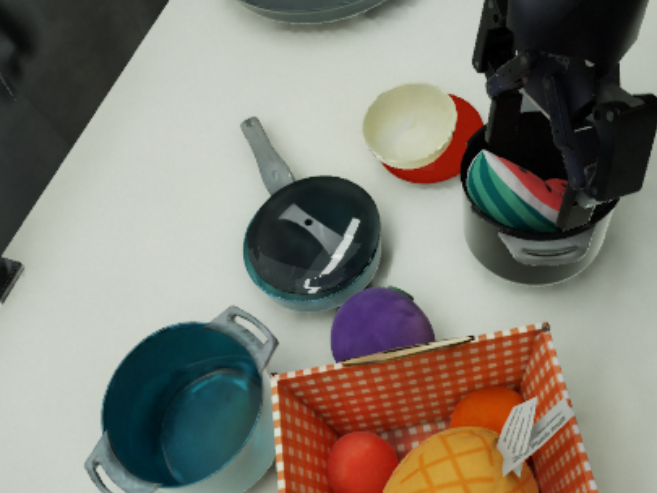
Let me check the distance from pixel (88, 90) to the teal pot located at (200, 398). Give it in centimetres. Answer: 110.5
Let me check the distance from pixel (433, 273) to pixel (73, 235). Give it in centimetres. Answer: 33.5
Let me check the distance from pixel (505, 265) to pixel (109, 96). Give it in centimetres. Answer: 45.5
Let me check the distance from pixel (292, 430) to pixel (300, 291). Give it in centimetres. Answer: 13.7
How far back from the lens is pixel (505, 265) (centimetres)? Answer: 52.4
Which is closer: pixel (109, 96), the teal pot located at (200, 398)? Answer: teal pot located at (200, 398)
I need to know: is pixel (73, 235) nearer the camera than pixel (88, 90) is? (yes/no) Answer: yes
